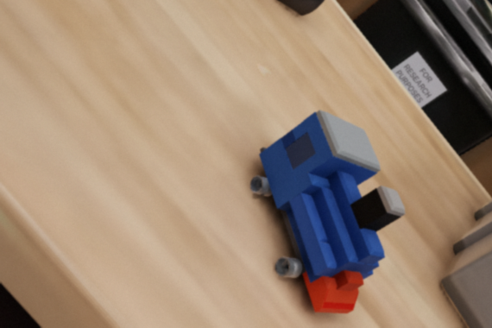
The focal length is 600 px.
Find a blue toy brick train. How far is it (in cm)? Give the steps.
Position in the image: (324, 221)
Endpoints: (284, 134), (363, 281)
Size in the image = √((363 - 284)² + (281 - 134)²) = 167 px
Actual size ≈ 9.9 cm
Distance = focal length × actual size / size in the image = 600 × 9.9 / 167 = 35.6 cm
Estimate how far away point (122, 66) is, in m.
0.347
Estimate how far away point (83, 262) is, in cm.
25.1
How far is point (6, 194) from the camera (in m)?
0.242
